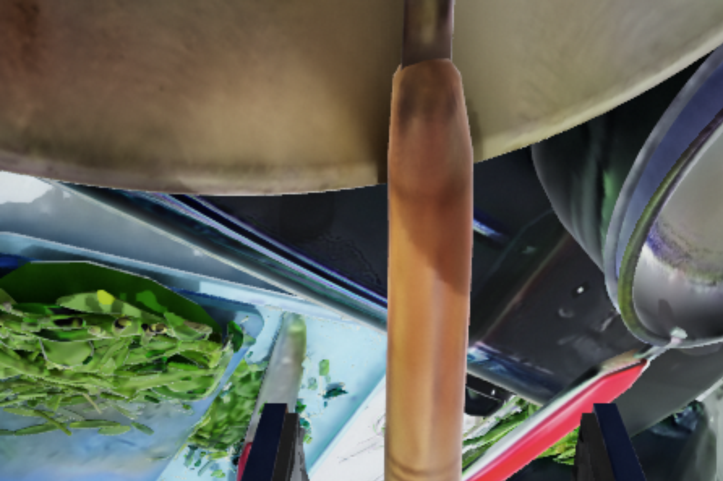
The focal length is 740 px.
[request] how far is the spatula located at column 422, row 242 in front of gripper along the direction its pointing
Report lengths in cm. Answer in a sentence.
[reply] To be level with the spatula located at column 422, row 242, the gripper must still advance 3.1 cm.
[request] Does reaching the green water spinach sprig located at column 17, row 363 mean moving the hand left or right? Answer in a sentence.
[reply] For alignment with the green water spinach sprig located at column 17, row 363, the direction of travel is left.
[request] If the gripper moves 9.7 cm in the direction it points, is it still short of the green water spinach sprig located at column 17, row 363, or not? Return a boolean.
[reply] true
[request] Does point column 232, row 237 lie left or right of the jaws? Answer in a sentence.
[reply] Relative to my fingers, point column 232, row 237 is on my left.
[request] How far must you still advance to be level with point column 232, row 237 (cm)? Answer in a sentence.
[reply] Counting only the direction the gripper points, point column 232, row 237 is ahead of the jaw tips by 14.4 cm.
